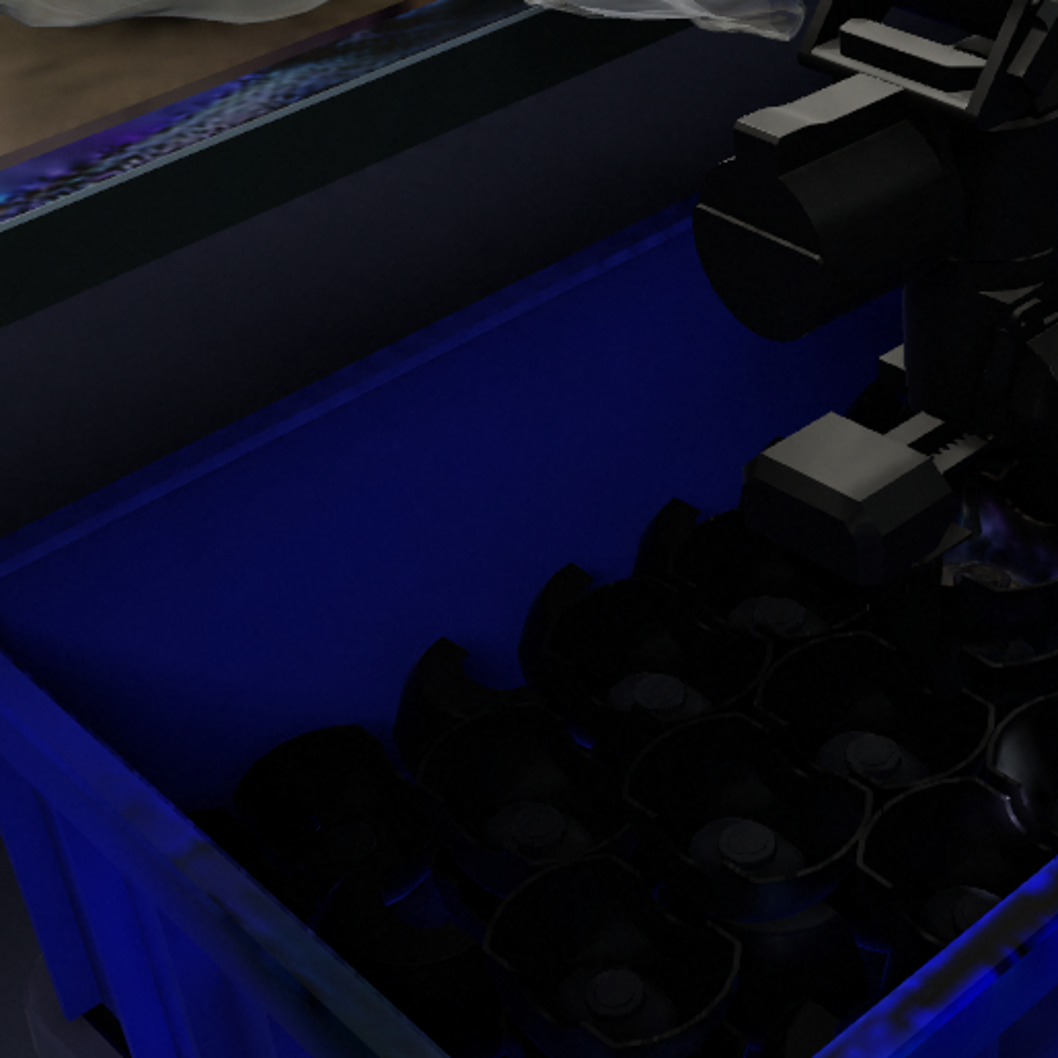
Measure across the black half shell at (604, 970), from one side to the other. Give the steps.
True size ≈ 6.3 cm
Opposite edges: (546, 1055), (655, 898)
Size in pixels = √((655 − 546)² + (1055 − 898)²) = 191 px
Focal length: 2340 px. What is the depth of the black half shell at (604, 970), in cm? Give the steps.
Depth = focal length × true size / size in pixels = 2340 × 6.3 / 191 = 77.2 cm
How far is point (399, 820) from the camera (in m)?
0.900
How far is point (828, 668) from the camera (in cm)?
85.0
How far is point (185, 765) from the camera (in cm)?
87.1
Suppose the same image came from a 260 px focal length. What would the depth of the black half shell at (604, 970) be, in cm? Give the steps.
Depth = focal length × true size / size in pixels = 260 × 6.3 / 191 = 8.6 cm
